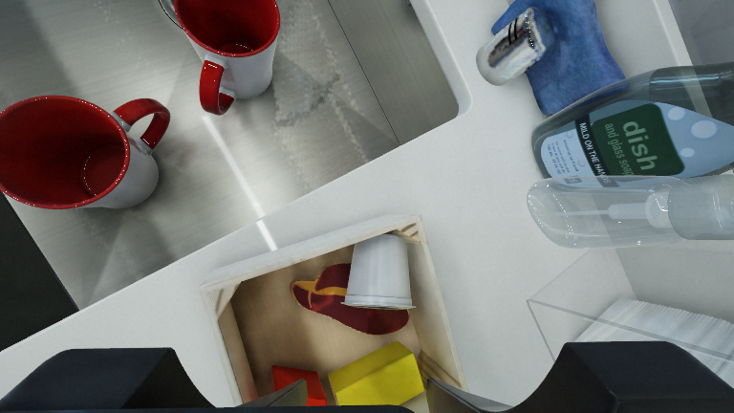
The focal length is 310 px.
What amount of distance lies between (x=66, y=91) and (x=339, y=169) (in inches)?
12.00

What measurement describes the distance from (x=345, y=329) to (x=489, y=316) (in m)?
0.137

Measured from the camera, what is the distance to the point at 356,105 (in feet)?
1.421

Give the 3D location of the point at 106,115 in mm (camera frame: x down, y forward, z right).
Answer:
(-73, 251, -209)

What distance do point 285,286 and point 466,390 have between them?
140mm

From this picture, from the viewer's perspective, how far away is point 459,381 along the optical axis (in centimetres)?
20.3

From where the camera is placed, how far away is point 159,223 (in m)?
0.352

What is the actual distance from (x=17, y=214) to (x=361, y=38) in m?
0.417

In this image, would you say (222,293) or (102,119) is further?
(102,119)

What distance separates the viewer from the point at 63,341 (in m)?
0.188

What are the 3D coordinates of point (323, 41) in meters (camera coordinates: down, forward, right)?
(-0.223, 0.424, -0.059)

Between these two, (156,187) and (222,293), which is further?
(156,187)

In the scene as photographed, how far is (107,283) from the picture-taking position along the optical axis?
33.3 cm

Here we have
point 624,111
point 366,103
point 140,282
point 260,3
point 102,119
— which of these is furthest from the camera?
point 366,103

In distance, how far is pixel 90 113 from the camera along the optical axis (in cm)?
26.3

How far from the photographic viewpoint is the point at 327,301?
0.736ft

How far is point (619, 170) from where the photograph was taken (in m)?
0.243
